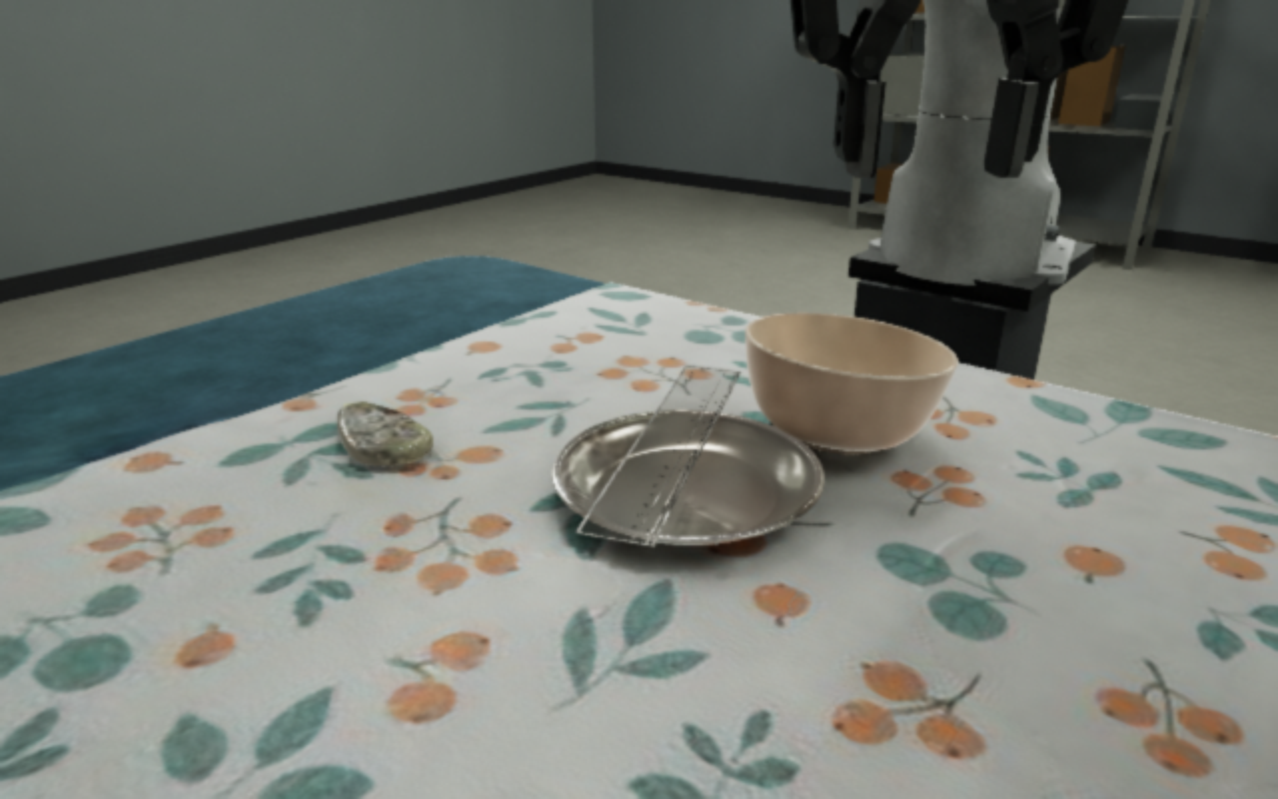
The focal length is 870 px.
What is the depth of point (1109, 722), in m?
0.314
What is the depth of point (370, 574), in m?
0.398
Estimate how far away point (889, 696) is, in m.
0.326
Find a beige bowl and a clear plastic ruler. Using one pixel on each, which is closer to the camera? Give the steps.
Beige bowl: at (811, 390), depth ~ 45.4 cm
Clear plastic ruler: at (705, 396), depth ~ 53.4 cm
Compare the depths: 45.4 < 53.4
Answer: beige bowl
